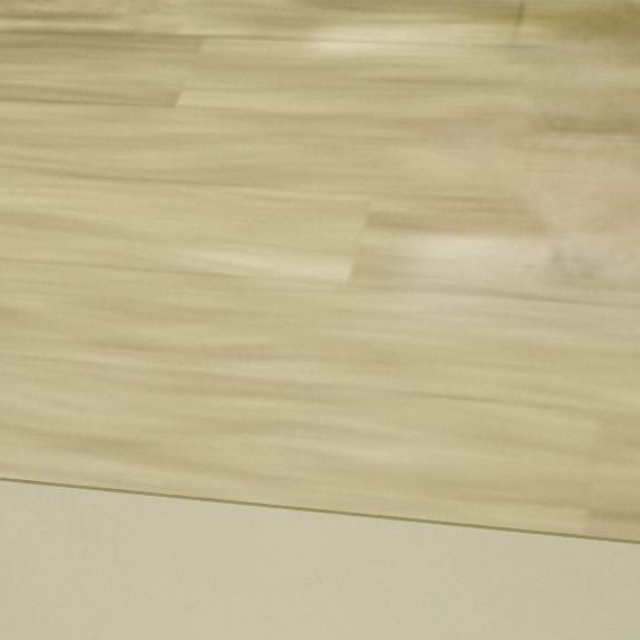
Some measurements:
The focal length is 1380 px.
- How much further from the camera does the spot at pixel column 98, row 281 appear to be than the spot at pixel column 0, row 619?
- The depth gap between the spot at pixel column 0, row 619 and the farther spot at pixel column 98, row 281 is 1.37 m.
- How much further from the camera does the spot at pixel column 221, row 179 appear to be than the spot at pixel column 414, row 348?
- The depth gap between the spot at pixel column 414, row 348 and the farther spot at pixel column 221, row 179 is 0.24 m.
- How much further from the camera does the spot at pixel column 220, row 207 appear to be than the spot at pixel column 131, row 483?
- The depth gap between the spot at pixel column 131, row 483 and the farther spot at pixel column 220, row 207 is 0.26 m.
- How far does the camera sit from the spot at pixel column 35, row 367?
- Seen from the camera, the spot at pixel column 35, row 367 lies at a depth of 1.64 m.
